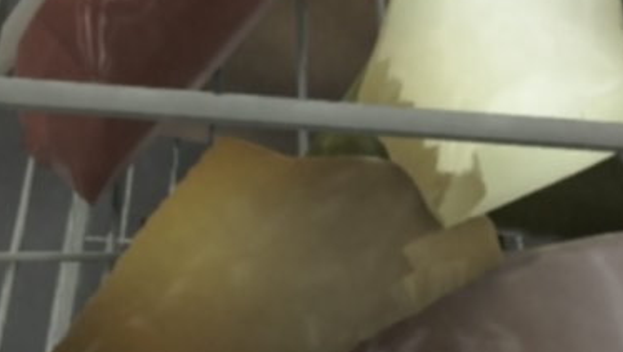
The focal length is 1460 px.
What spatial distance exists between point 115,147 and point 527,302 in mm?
103

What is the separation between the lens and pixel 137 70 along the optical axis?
0.330 meters

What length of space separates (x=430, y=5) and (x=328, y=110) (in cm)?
9.1

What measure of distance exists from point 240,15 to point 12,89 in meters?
0.166

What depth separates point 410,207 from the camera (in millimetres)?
272

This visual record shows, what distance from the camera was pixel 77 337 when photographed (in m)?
0.263

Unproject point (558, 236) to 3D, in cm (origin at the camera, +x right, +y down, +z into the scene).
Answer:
(5.5, 1.3, 32.5)

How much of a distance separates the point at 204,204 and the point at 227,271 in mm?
19

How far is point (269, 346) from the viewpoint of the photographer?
261 mm

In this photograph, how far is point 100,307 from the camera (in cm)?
26.9

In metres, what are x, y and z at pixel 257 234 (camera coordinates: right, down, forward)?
(-0.010, 0.011, 0.270)

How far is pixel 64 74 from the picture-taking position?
1.071ft

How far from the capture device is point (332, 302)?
265 mm

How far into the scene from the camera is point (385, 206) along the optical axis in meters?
0.271
